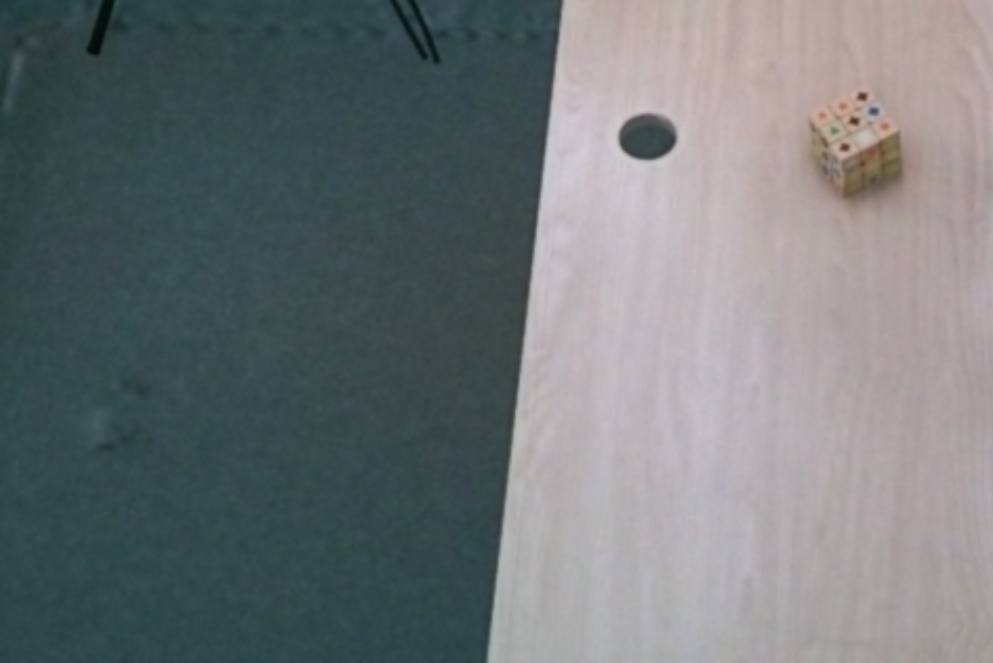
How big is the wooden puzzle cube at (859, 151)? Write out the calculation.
Physical size ≈ 7.6 cm
Edge pixels: (834, 101), (875, 182)
Size in the image = sqrt((875 - 834)^2 + (182 - 101)^2) = 91 px
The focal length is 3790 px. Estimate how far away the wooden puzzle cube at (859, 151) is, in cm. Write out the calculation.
Depth = focal length * physical size / size in the image = 3790 * 7.6 / 91 = 316.5 cm
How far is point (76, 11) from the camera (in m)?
4.186
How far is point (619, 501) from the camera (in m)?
2.984
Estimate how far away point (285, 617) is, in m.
3.709
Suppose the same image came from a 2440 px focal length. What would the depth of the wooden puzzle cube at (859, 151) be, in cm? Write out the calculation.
Depth = focal length * physical size / size in the image = 2440 * 7.6 / 91 = 203.8 cm
